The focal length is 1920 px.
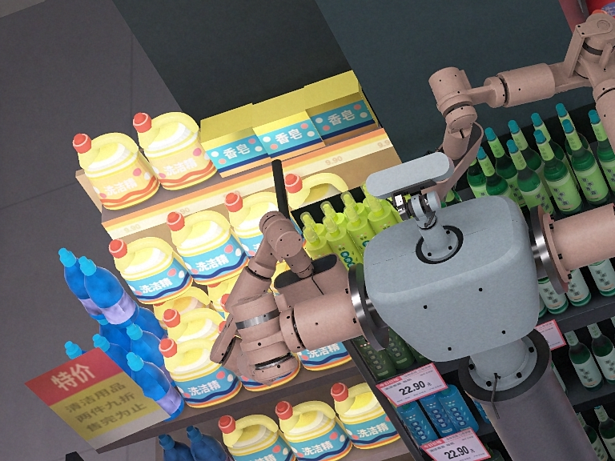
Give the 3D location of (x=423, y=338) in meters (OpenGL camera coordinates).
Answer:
(0.211, -0.198, -3.495)

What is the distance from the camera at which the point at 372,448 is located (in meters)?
4.814

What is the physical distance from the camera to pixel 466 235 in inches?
135.29

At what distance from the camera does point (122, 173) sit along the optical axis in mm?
4441

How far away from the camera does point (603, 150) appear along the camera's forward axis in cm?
397.2

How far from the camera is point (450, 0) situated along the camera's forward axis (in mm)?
3814

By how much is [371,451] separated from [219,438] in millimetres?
455

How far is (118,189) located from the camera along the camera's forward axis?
4472mm

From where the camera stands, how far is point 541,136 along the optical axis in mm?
3937

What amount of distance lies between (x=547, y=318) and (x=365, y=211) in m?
0.517

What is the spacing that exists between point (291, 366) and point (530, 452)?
1.768 feet

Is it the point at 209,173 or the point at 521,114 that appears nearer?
the point at 521,114

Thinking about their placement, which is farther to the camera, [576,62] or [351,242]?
[351,242]

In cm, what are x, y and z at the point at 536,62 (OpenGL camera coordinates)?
(47.1, 34.6, -394.1)

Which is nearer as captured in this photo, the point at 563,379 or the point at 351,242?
the point at 351,242

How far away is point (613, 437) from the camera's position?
4.612 metres

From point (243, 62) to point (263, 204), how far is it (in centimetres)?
33.4
